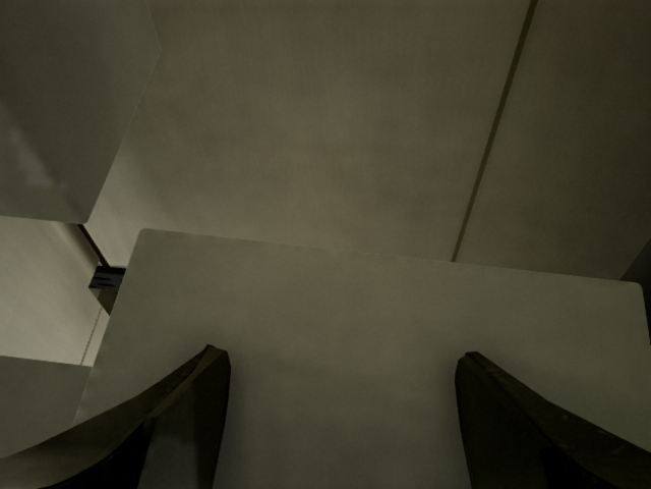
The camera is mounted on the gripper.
When you look at this picture and think about how far things are from the camera, which would you say is nearer, the surface at (x=609, y=316) or the surface at (x=119, y=268)?
Answer: The surface at (x=609, y=316)
When you look at this picture and think about how far things are from the camera, which would you say is nearer, the surface at (x=62, y=179) or the surface at (x=276, y=410)?
Answer: The surface at (x=276, y=410)
Checking: how far is the surface at (x=276, y=410) from the surface at (x=609, y=316)?
Answer: About 9.5 cm
Camera-to-surface at (x=396, y=354) range?
Answer: About 15.4 cm
How far from the camera would you say the surface at (x=402, y=284) is?
Answer: About 16.4 cm
